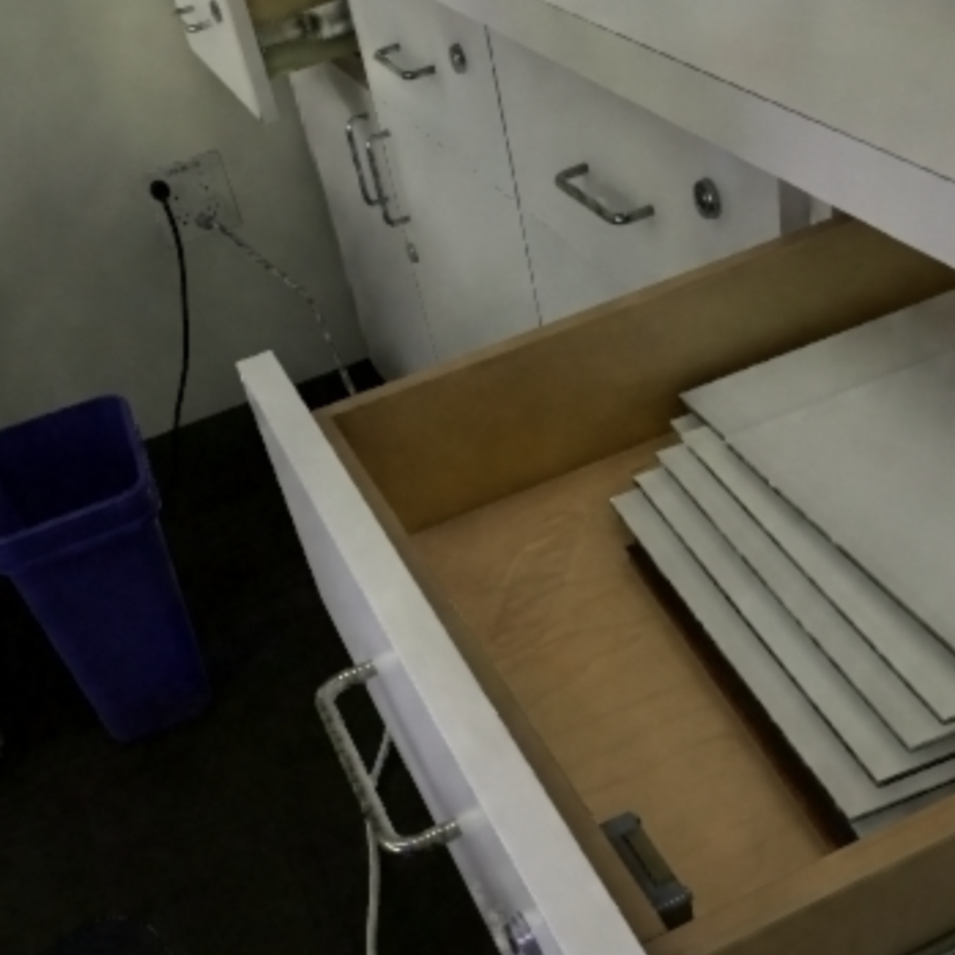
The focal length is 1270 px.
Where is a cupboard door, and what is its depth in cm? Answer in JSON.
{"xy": [493, 275], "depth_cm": 125.6}
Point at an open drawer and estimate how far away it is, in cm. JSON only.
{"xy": [619, 764], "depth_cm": 51.4}
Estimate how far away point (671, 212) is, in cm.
82.8
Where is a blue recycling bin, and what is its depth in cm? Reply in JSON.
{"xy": [121, 638], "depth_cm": 152.0}
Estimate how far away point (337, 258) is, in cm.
200.8
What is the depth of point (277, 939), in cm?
136.3
